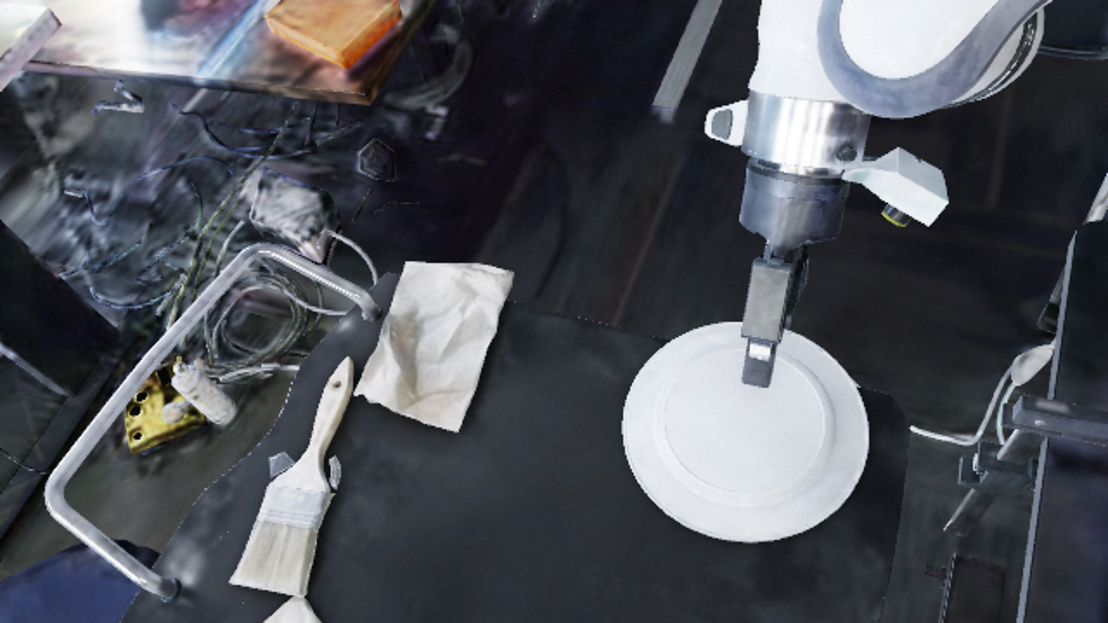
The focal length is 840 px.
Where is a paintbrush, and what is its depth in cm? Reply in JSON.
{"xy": [279, 570], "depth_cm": 65.7}
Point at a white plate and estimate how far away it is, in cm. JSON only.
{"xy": [743, 440], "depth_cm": 65.5}
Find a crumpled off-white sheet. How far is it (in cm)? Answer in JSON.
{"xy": [414, 346], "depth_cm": 76.2}
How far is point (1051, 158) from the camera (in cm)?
164.5
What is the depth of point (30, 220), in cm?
200.8
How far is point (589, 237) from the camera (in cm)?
171.6
